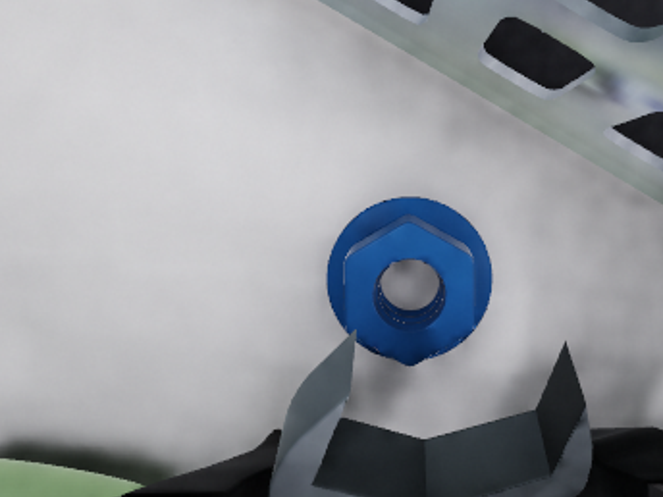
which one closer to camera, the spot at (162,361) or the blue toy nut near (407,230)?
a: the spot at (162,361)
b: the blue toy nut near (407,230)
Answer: b
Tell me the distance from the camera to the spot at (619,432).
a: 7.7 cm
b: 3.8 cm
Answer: a
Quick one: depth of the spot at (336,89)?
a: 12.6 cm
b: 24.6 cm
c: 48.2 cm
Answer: a
